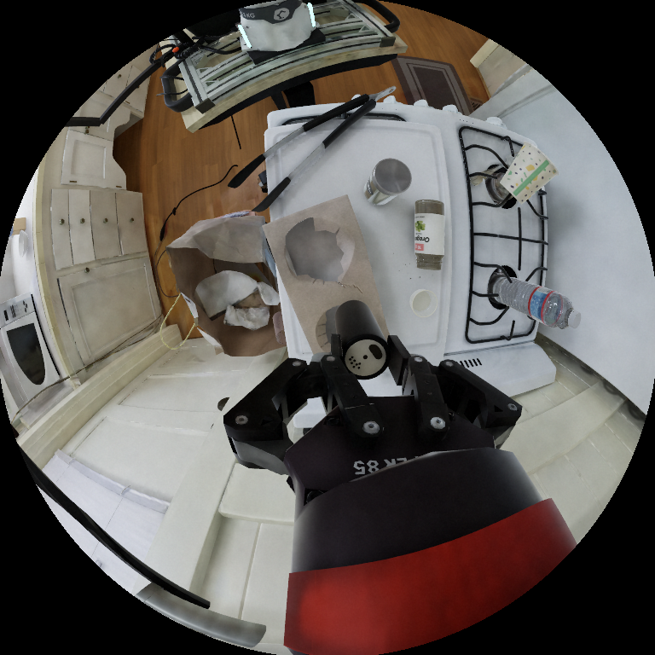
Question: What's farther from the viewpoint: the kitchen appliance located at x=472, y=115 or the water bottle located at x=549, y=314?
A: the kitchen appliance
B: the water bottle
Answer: A

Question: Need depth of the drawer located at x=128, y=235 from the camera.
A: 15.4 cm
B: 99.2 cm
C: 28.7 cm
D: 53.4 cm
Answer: B

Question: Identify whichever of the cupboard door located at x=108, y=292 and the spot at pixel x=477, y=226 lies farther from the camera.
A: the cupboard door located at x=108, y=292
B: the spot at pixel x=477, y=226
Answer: A

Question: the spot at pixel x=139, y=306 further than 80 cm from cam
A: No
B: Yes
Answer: B

